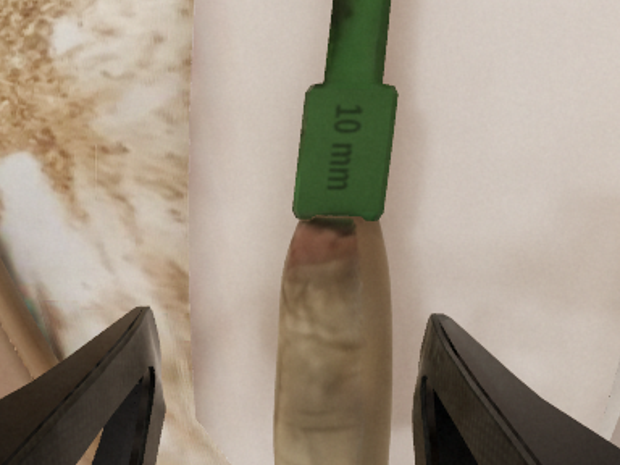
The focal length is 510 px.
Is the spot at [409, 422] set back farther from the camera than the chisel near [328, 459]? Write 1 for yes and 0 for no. 1
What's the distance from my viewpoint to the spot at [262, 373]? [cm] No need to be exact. 14 centimeters from the camera.
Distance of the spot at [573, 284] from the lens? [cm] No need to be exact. It's roughly 13 centimeters from the lens.
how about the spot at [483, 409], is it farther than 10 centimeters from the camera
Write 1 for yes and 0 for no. 0
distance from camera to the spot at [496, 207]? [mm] It's roughly 128 millimeters from the lens.
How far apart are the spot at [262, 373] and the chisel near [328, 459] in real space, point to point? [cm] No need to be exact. Best guess: 4 centimeters.
